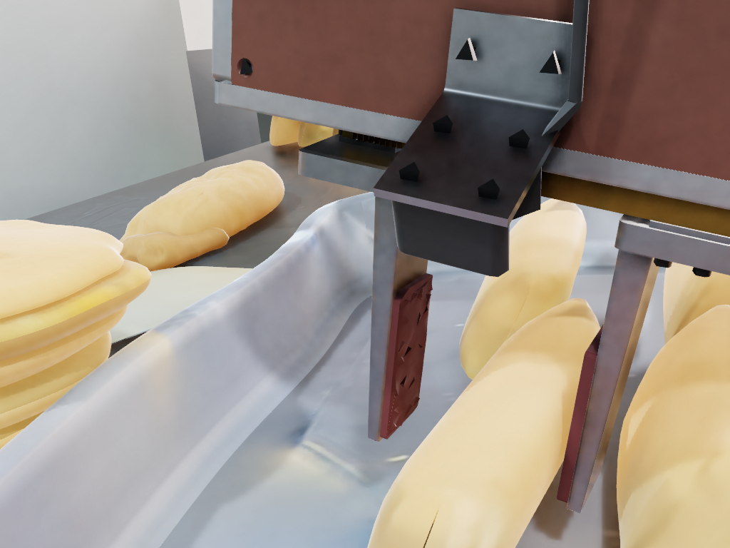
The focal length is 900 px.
Given the elongated loaf near (177,211) and point (133,511), the farther one from the lens is the elongated loaf near (177,211).
Point (120,507) and the elongated loaf near (177,211) sit about 31 cm from each other.
How much farther point (21,354) is than point (435,523) from the camera: 6 cm.
